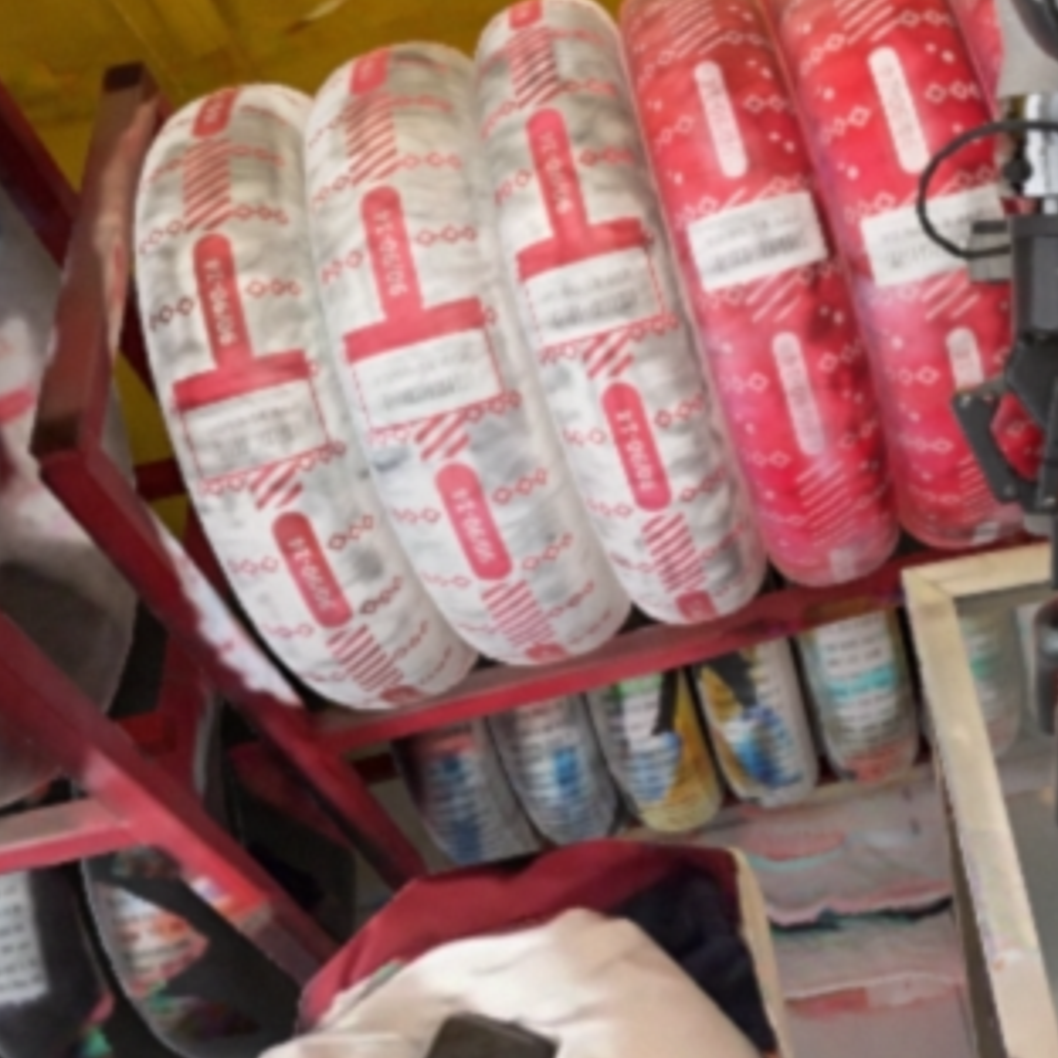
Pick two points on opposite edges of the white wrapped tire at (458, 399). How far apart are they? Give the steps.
Physical size ~ 46.3 cm
Endpoints: (359, 58), (536, 664)
Size in pixels = sqrt((536 - 359)**2 + (664 - 58)**2) = 631 px
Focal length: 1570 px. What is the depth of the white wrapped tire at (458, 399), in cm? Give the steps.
Depth = focal length * physical size / size in pixels = 1570 * 46.3 / 631 = 115.2 cm
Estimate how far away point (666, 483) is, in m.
1.062
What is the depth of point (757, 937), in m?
1.112
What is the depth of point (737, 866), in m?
1.152
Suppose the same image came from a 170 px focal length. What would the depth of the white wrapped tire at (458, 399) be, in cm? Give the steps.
Depth = focal length * physical size / size in pixels = 170 * 46.3 / 631 = 12.5 cm
